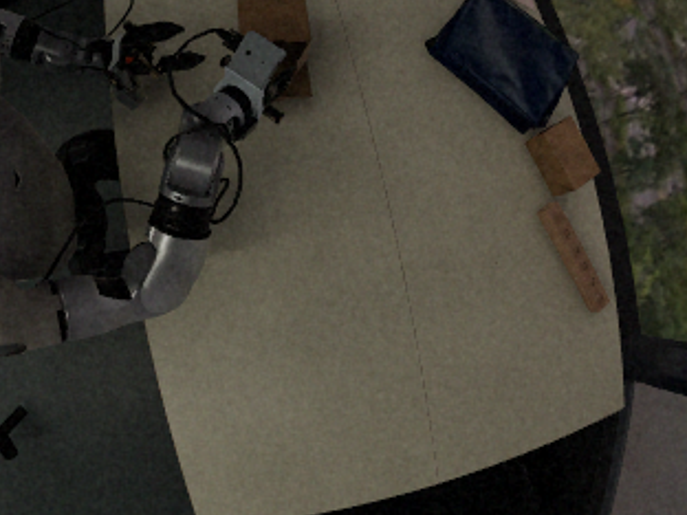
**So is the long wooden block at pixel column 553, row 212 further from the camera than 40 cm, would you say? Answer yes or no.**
yes

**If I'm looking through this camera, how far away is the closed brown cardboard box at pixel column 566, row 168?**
65.1 cm

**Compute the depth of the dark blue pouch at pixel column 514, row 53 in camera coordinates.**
66.0 cm

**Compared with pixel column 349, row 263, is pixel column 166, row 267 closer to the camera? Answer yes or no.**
yes

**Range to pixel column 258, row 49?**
45.2 cm

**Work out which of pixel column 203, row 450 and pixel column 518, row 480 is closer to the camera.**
pixel column 203, row 450

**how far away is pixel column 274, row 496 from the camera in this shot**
66.1 cm

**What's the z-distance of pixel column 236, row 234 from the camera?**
65.8 cm

